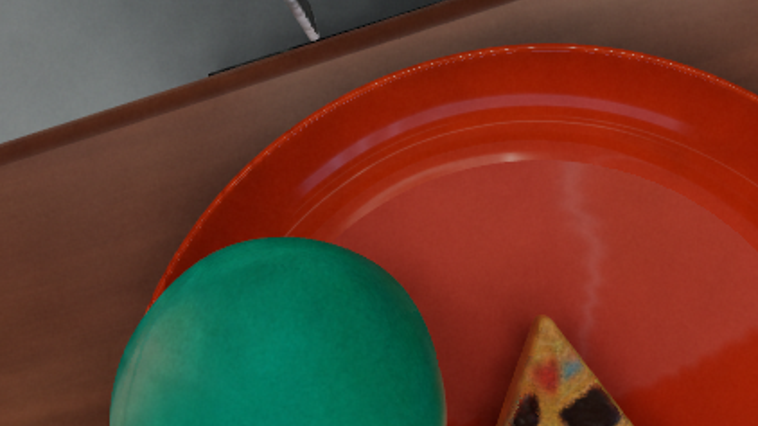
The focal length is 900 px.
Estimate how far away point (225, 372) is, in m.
0.149
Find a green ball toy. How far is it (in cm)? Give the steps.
Position in the image: (286, 412)
Edges: (111, 402), (445, 402)
Size in pixels = 445 − 111 = 334 px
Physical size ≈ 5.9 cm
Depth = focal length × physical size / size in pixels = 900 × 5.9 / 334 = 15.9 cm
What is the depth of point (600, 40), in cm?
20.8
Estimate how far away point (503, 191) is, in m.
0.207
